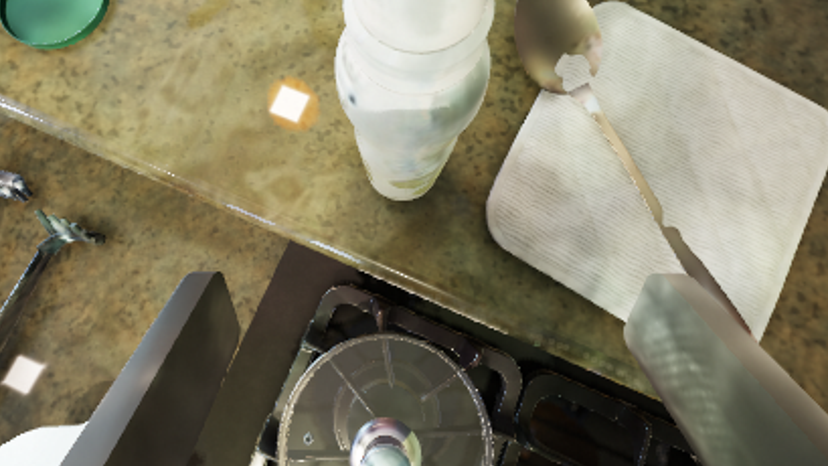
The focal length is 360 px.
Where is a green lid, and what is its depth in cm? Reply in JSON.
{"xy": [27, 3], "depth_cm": 29.7}
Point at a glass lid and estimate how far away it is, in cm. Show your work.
Pixel: (422, 452)
Edge pixels: (277, 450), (493, 450)
Size in pixels = 493 - 277 = 216 px
Physical size ≈ 19.1 cm
Depth = focal length * physical size / size in pixels = 360 * 19.1 / 216 = 31.8 cm
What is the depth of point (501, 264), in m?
0.26
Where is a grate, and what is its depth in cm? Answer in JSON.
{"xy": [644, 426], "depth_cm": 33.6}
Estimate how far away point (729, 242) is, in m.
0.25
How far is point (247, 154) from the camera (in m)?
0.27
